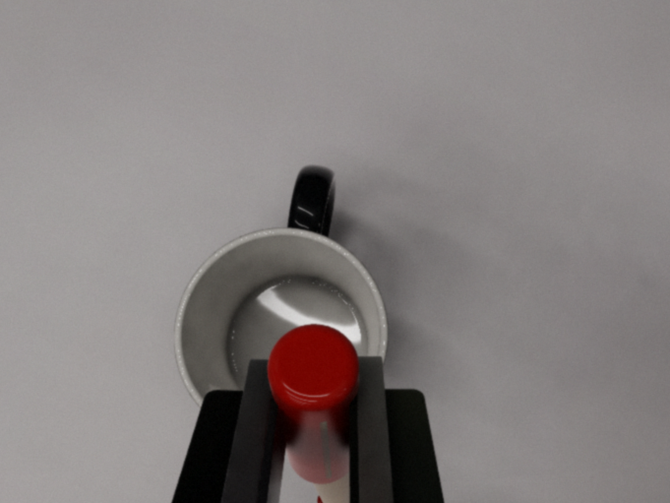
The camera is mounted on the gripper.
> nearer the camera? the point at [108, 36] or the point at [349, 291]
the point at [349, 291]
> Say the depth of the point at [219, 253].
around 24.8 cm
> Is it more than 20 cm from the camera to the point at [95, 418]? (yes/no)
yes
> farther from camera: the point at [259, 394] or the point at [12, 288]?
the point at [12, 288]
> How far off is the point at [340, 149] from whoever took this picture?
around 35.9 cm
